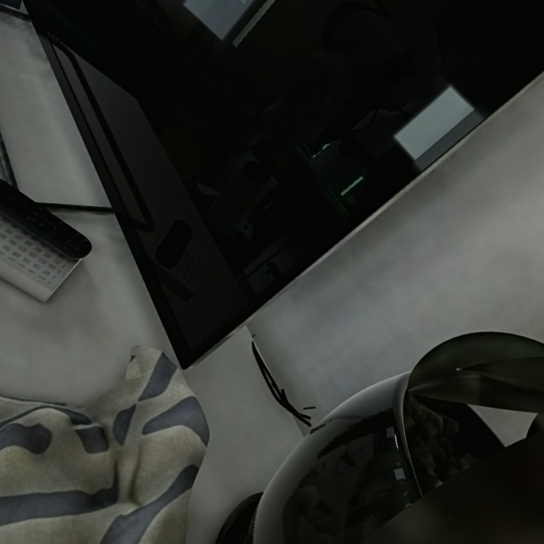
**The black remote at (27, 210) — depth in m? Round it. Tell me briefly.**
Estimated at 0.42m.

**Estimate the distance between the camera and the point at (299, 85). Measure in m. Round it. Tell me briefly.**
Depth: 0.37m.

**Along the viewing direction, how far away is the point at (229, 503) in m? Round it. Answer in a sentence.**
It's roughly 0.41m from the lens.

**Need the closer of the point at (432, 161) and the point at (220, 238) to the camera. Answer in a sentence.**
Pretty sure it's the point at (432, 161).

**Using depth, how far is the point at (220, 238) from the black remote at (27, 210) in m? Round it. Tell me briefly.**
0.20m or so.

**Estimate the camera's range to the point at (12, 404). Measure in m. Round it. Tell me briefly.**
About 0.32m.

